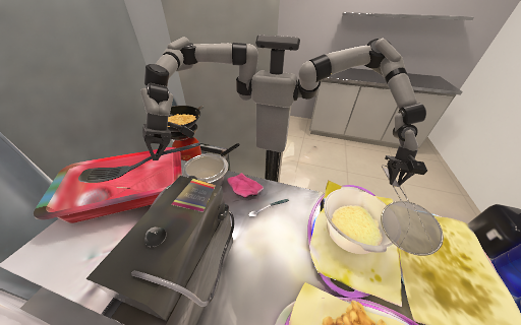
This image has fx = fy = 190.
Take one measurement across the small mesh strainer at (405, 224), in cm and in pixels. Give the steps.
Physical size ≈ 15.4 cm
Edges: (390, 241), (423, 207)
Apparent size = sqrt((423 - 390)^2 + (241 - 207)^2) = 47 px
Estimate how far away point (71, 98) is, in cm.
110.5
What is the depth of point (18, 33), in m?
0.87
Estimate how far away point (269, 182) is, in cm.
103.9
